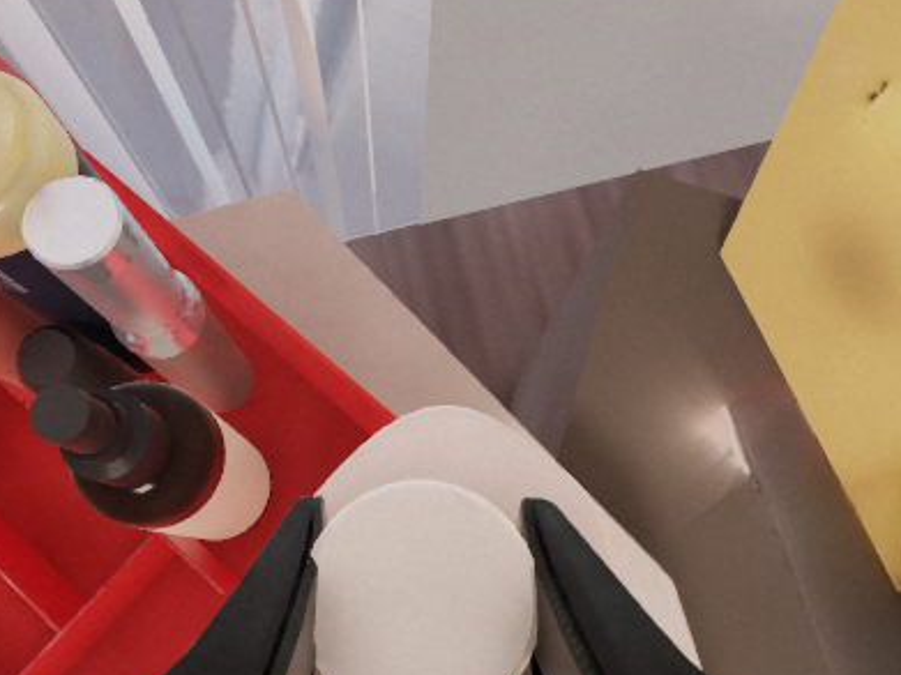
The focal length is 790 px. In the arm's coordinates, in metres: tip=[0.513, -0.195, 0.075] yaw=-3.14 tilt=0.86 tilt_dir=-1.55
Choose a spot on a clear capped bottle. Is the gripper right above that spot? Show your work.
Clear capped bottle: pixel (199, 365)
Spot straight below the gripper: (415, 544)
Offset right in the image ≈ -0.071 m
Offset up in the image ≈ 0.063 m
Image right, in the arm's axes = (cos(yaw), sin(yaw)) = (cos(-3.14), sin(-3.14)) = (-1.000, -0.002)
Image up, in the arm's axes = (-sin(yaw), cos(yaw)) = (0.002, -1.000)
Move = offset right × image right + offset up × image up = -0.071 × (-1.000, -0.002) + 0.063 × (0.002, -1.000) = (0.071, -0.063) m
New position = tip + move = (0.513, -0.195) + (0.071, -0.063) = (0.584, -0.258) m
Length of the move = √(0.071² + (-0.063)²) = 0.095 m
Lined up (within 0.02 m)? 0.095 ≥ 0.02, so no
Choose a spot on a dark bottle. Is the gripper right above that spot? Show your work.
Dark bottle: pixel (187, 489)
Spot straight below the gripper: (415, 544)
Offset right in the image ≈ -0.061 m
Offset up in the image ≈ 0.017 m
Image right, in the arm's axes = (cos(yaw), sin(yaw)) = (cos(-3.14), sin(-3.14)) = (-1.000, -0.002)
Image up, in the arm's axes = (-sin(yaw), cos(yaw)) = (0.002, -1.000)
Move = offset right × image right + offset up × image up = -0.061 × (-1.000, -0.002) + 0.017 × (0.002, -1.000) = (0.061, -0.017) m
New position = tip + move = (0.513, -0.195) + (0.061, -0.017) = (0.574, -0.212) m
Length of the move = √(0.061² + (-0.017)²) = 0.063 m
Lined up (within 0.02 m)? 0.063 ≥ 0.02, so no
